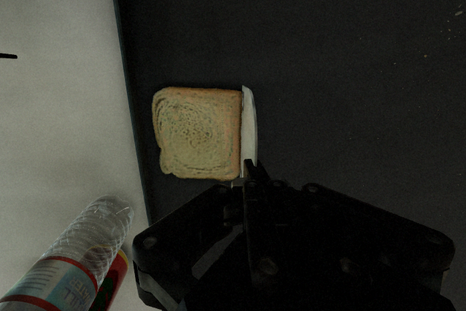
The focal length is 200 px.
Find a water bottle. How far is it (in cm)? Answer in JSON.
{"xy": [49, 281], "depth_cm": 16.0}
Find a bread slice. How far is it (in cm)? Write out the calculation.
Position in the image: (196, 153)
Edges: (186, 90), (191, 178)
Apparent size = sqrt((191 - 186)^2 + (178 - 90)^2) = 88 px
Real size: about 10.3 cm
Depth = focal length * real size / apparent size = 200 * 10.3 / 88 = 23.4 cm
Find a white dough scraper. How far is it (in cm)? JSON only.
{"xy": [248, 148], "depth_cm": 17.8}
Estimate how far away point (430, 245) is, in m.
0.077
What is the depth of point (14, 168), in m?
0.272
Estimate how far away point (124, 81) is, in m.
0.232
